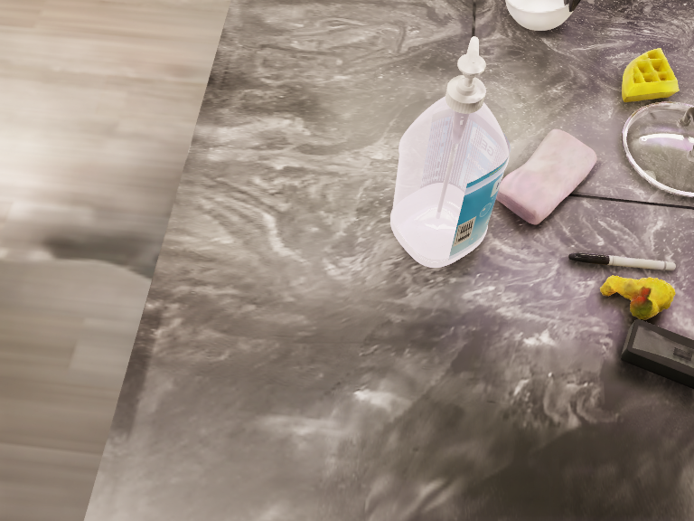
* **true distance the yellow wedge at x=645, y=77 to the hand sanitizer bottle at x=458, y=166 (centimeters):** 47.5
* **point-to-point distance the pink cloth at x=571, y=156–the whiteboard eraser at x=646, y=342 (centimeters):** 28.1
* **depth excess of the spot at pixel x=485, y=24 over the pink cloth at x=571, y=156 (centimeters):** 17.7
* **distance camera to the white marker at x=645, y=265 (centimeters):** 100.8
